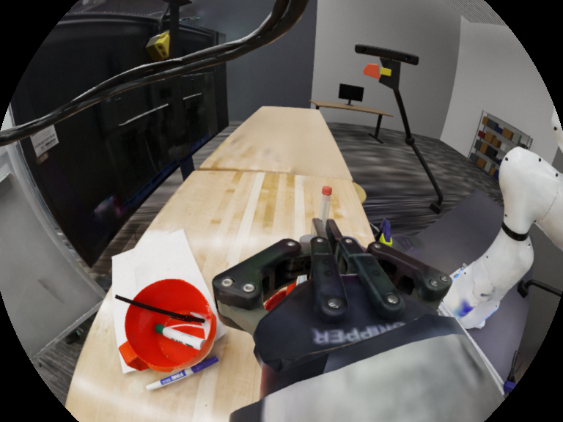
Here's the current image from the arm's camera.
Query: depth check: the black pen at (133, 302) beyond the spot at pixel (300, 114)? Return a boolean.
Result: false
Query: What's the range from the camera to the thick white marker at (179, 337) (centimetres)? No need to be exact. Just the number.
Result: 22
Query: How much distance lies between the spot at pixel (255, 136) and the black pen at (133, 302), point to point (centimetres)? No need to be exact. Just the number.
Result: 98
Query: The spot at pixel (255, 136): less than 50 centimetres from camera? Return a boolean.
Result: false
